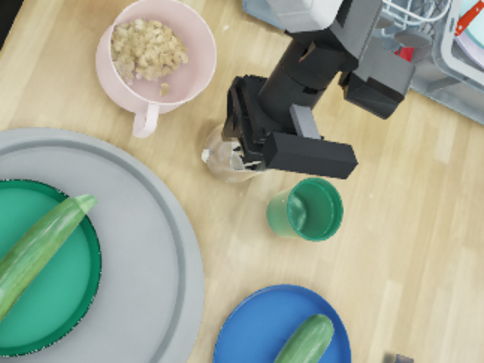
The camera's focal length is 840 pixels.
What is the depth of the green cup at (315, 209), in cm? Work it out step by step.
Physical size ≈ 9.8 cm
Edges: (265, 209), (343, 209)
Size in the image = 343 − 265 = 78 px
Depth = focal length × physical size ÷ size in the image = 840 × 9.8 ÷ 78 = 105.5 cm
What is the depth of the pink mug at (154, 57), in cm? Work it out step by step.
Physical size ≈ 14.1 cm
Edges: (108, 95), (202, 18)
Size in the image = √((202 − 108)² + (95 − 18)²) = 122 px
Depth = focal length × physical size ÷ size in the image = 840 × 14.1 ÷ 122 = 97.1 cm
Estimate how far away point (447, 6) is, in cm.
110.2
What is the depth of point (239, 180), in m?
1.021
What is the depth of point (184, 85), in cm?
102.9
